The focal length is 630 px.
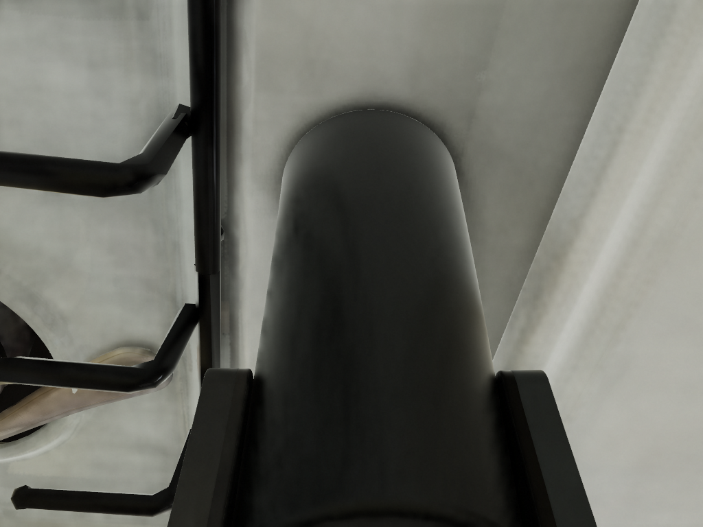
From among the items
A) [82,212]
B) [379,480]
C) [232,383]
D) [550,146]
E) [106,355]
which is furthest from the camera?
[106,355]

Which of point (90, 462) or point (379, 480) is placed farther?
point (90, 462)

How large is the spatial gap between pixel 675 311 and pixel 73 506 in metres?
0.171

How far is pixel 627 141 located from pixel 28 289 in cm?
18.2

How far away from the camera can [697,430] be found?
141 mm

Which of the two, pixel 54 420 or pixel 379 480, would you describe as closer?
pixel 379 480

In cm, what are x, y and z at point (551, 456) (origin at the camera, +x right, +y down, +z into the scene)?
(2.6, 2.5, 8.0)

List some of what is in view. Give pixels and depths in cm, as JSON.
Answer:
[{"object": "stove grate", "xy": [172, 350], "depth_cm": 16.2}, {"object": "black cylinder", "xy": [416, 389], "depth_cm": 7.7}]

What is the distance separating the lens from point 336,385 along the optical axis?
0.078 m

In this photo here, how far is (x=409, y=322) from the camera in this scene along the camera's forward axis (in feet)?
0.282

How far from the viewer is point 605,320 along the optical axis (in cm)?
12.2

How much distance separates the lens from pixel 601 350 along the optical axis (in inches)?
4.95

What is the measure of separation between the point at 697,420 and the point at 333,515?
0.107m

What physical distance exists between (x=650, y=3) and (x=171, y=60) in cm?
10.7

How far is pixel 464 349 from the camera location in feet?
0.287

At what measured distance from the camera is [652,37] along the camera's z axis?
8.9cm

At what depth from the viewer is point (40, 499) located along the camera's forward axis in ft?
0.605

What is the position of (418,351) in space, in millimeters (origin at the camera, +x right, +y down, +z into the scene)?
(9, 12, 82)
